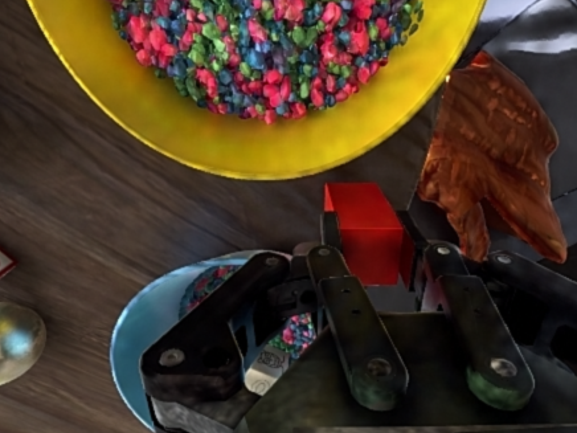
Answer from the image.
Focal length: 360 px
Depth of the yellow bowl at <82, 21> from the viewer? -> ~15.8 cm
Find which of the spot at <462, 221> and the spot at <262, 106> lies farther from the camera. -> The spot at <462, 221>
Does the spot at <351, 199> sit beyond the 35 cm mark from the camera? -> No
i need the depth for the spot at <391, 215> -> ~16.0 cm
Work out whether the spot at <463, 298> or the spot at <504, 363> is the more distant one. -> The spot at <463, 298>
